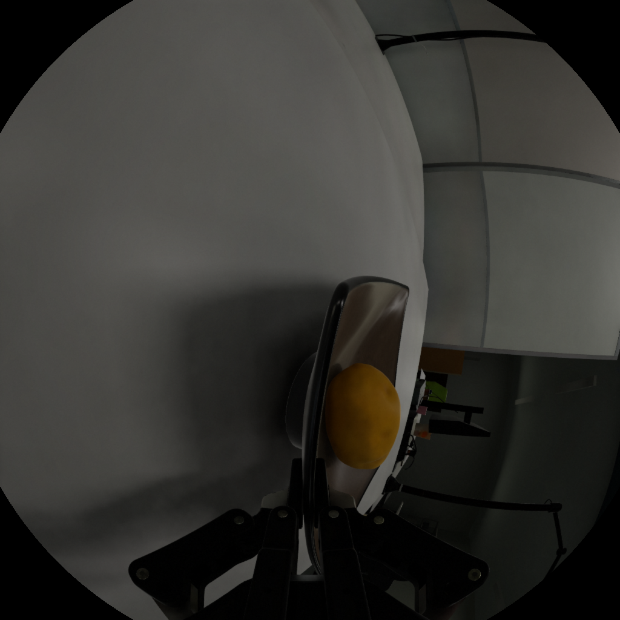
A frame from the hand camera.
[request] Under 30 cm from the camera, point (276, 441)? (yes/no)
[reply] yes
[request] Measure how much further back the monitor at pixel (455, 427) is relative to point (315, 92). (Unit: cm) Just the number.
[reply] 74.1
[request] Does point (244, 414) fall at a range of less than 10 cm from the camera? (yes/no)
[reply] no
